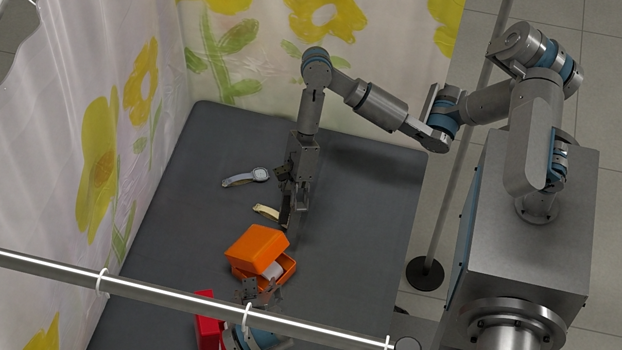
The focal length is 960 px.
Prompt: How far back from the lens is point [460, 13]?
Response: 6.2 ft, roughly.

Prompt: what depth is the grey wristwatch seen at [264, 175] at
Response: Approximately 7.3 ft.

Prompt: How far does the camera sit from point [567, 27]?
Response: That's 11.6 ft.

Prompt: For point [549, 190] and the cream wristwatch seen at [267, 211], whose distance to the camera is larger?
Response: The farther one is the cream wristwatch seen at [267, 211].

